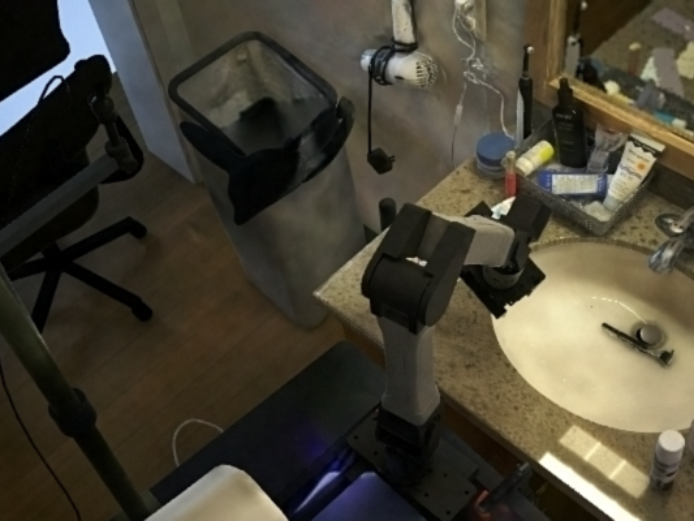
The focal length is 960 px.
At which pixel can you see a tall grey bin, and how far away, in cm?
(291, 164), 221.8 cm

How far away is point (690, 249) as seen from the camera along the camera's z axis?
5.321ft

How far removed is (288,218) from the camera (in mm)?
2384

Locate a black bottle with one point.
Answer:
[564, 130]

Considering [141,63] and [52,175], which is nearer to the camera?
[52,175]

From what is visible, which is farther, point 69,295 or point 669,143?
point 69,295

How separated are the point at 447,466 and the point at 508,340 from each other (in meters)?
0.355

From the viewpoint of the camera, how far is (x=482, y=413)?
1494 mm

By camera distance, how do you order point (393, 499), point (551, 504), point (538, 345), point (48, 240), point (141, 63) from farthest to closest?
1. point (141, 63)
2. point (48, 240)
3. point (538, 345)
4. point (551, 504)
5. point (393, 499)

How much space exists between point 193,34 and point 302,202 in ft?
2.407

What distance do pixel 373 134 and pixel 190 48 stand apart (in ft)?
2.545

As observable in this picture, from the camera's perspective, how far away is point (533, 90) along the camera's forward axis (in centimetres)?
178.6

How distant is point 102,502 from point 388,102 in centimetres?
124.9

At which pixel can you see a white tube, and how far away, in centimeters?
[649,153], 163.8 centimeters

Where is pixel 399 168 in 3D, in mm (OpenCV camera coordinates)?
(129, -228, 2398)

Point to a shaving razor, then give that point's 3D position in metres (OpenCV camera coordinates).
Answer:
[658,353], at (0.540, 0.162, 1.676)

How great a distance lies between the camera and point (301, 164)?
2.240m

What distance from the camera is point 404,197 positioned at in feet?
8.114

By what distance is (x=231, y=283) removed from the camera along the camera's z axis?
2880mm

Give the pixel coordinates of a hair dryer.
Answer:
(406,64)

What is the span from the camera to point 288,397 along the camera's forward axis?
156.1 cm

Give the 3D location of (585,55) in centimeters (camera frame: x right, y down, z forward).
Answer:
(40.9, -35.2, 165.6)
